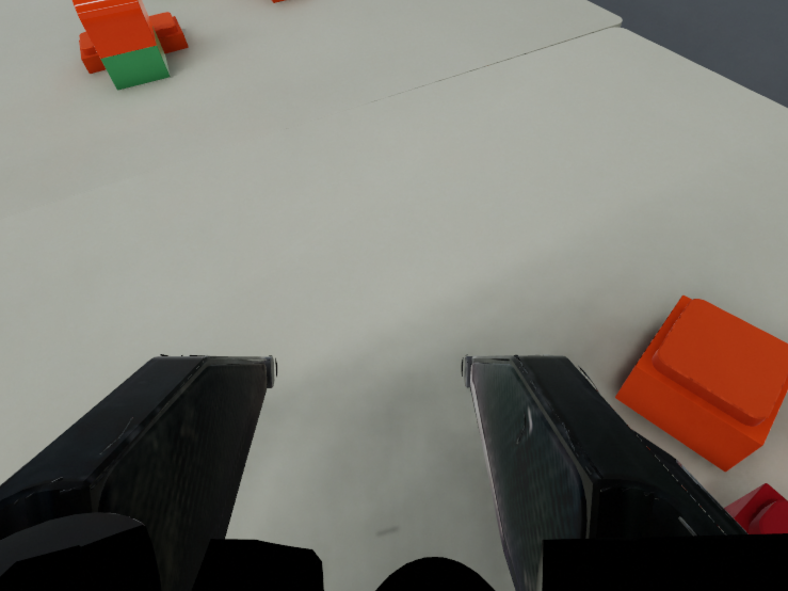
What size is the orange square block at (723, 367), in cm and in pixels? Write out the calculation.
Real span ≈ 3.7 cm
Endpoints: (676, 439), (752, 325)
Span in the image = √((752 - 676)² + (439 - 325)²) = 137 px
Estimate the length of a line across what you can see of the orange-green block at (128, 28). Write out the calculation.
Real span ≈ 3.6 cm
Endpoints: (93, 43), (150, 19)
Span in the image = √((150 - 93)² + (43 - 19)²) = 62 px
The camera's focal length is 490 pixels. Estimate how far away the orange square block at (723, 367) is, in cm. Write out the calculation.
Distance from the camera = focal length × real span / span in the image = 490 × 3.7 / 137 = 13.2 cm
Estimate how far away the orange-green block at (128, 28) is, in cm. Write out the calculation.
Distance from the camera = focal length × real span / span in the image = 490 × 3.6 / 62 = 28.5 cm
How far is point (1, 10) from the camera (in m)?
0.390
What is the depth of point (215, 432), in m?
0.065
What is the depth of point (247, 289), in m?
0.183
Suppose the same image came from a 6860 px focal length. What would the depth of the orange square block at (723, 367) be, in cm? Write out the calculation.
Distance from the camera = focal length × real span / span in the image = 6860 × 3.7 / 137 = 185.3 cm
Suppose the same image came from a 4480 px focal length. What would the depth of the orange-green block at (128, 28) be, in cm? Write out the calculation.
Distance from the camera = focal length × real span / span in the image = 4480 × 3.6 / 62 = 260.1 cm
